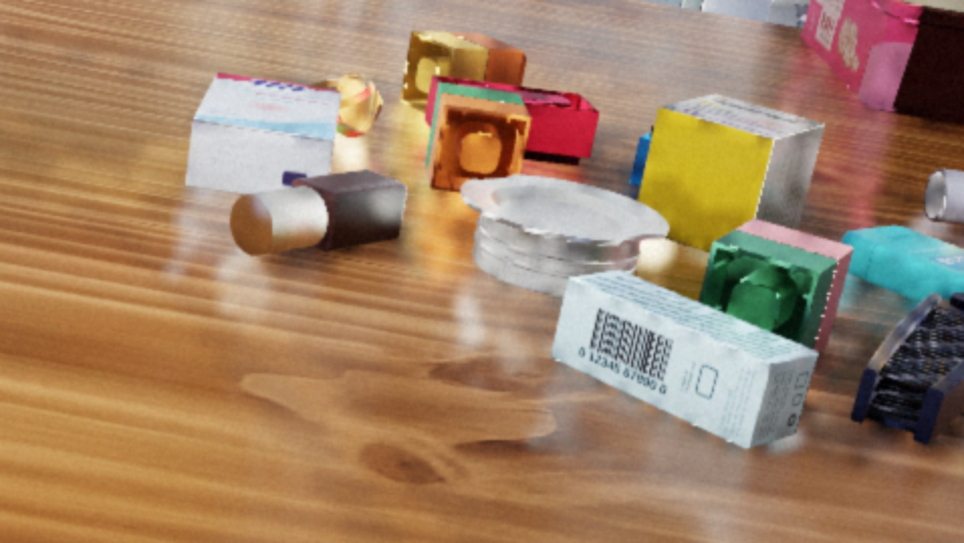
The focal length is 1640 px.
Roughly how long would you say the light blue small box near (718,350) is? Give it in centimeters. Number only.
6.9
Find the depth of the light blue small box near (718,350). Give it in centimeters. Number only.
41.0
